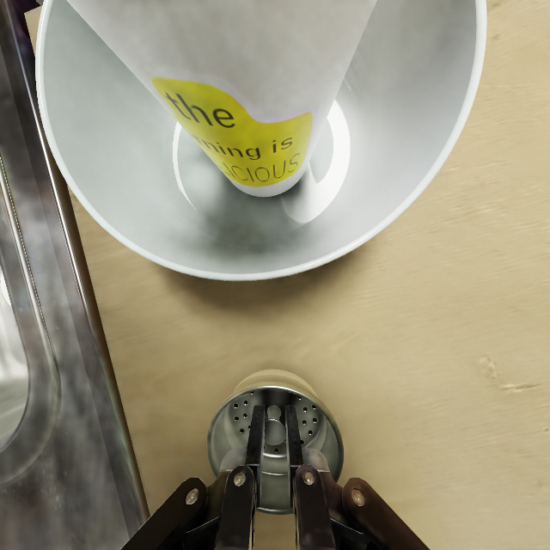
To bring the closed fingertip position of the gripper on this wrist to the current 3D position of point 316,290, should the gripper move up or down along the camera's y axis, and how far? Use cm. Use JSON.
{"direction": "up", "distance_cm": 8.7}

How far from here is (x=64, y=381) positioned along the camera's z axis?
6.14 inches

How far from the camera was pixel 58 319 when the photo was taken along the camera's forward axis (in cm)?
15.5

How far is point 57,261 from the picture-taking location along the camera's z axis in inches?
6.05

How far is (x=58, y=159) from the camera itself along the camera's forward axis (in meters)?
0.073

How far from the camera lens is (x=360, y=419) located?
130 millimetres

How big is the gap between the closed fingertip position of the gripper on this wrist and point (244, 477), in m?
0.048

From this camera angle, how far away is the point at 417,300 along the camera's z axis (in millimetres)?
125

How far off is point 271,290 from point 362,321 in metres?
0.072

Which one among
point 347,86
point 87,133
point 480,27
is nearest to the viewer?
point 480,27

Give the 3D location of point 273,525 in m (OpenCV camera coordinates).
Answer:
(-0.001, 0.201, 0.138)

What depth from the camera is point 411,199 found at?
0.062 metres

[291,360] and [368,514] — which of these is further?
[291,360]

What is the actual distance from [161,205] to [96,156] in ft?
0.109

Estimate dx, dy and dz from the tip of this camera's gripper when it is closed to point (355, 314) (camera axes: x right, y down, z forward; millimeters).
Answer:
(61, -70, 11)

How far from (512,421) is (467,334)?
0.227 ft

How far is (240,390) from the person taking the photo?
10.0 centimetres

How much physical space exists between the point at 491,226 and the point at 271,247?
0.156 meters

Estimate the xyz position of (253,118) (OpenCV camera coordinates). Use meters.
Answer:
(-0.006, -0.046, 0.050)

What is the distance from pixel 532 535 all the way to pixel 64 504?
0.383m

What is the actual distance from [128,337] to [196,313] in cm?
6.3

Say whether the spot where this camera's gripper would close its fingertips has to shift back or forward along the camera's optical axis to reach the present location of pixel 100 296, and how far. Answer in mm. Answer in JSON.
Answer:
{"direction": "forward", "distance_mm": 27}

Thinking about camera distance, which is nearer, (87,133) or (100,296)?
(87,133)

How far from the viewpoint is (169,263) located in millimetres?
70

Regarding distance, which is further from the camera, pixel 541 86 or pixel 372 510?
pixel 541 86

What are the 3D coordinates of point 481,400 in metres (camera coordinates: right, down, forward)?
(0.149, 0.091, 0.124)

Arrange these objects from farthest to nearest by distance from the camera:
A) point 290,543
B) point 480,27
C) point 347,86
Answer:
point 290,543 > point 347,86 > point 480,27
